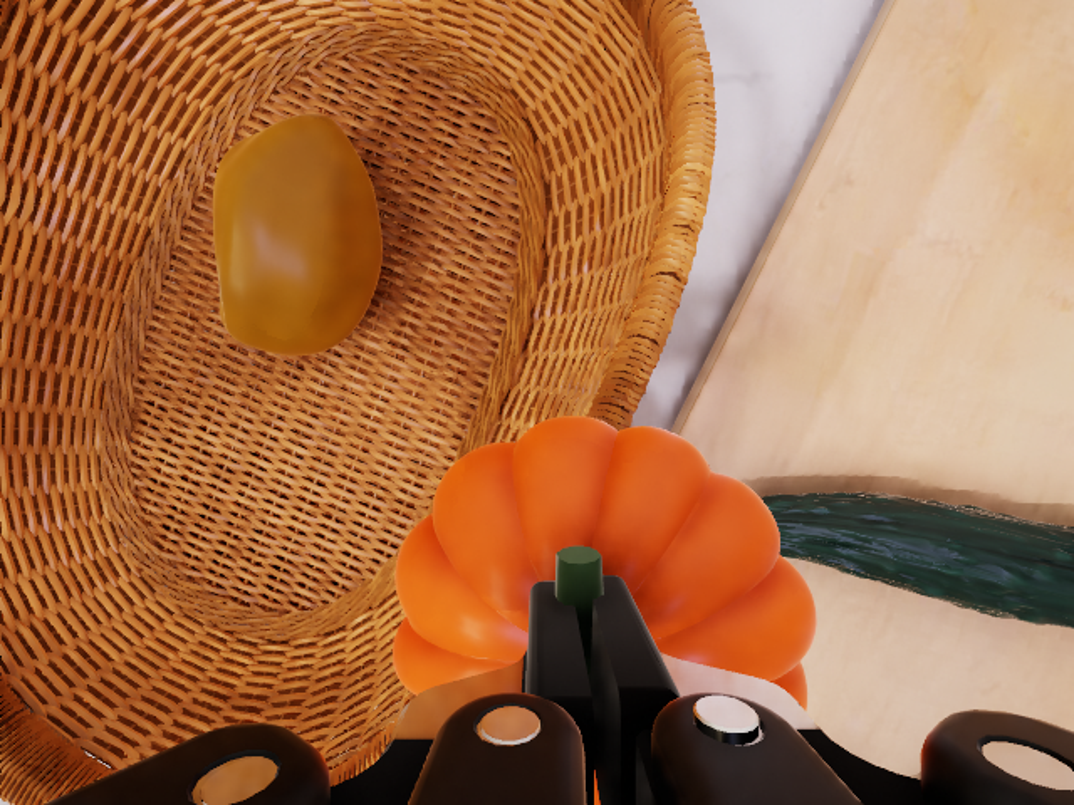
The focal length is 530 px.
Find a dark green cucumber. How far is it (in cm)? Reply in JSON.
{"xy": [957, 540], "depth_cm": 17.7}
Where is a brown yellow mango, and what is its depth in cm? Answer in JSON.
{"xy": [289, 289], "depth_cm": 19.7}
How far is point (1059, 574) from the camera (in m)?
0.17
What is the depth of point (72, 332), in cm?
24.3
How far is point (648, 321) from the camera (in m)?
0.17
